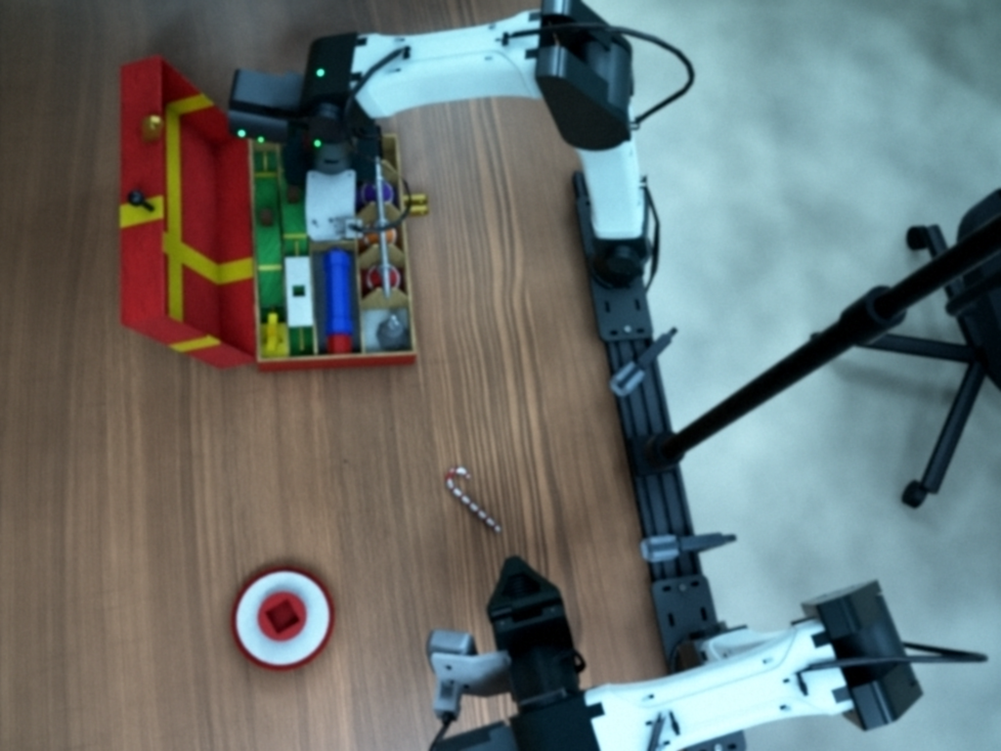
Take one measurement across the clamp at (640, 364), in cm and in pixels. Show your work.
Real size ≈ 11.4 cm
Edges: (614, 391), (677, 328)
Size in pixels = √((677 - 614)² + (391 - 328)²) = 89 px
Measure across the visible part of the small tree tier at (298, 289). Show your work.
Real size ≈ 13.7 cm
Edges: (295, 238), (302, 349)
Size in pixels = √((302 - 295)² + (349 - 238)²) = 111 px
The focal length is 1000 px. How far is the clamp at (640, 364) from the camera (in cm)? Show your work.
Distance from the camera = focal length × real size / size in pixels = 1000 × 11.4 / 89 = 128.1 cm
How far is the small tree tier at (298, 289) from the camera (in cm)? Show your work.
Distance from the camera = focal length × real size / size in pixels = 1000 × 13.7 / 111 = 123.4 cm
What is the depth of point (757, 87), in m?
2.33
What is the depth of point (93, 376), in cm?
115.0
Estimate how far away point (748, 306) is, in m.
2.16
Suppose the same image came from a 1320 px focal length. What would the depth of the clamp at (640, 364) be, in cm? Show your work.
Distance from the camera = focal length × real size / size in pixels = 1320 × 11.4 / 89 = 169.1 cm
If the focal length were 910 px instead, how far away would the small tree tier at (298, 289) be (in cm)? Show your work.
Distance from the camera = focal length × real size / size in pixels = 910 × 13.7 / 111 = 112.3 cm
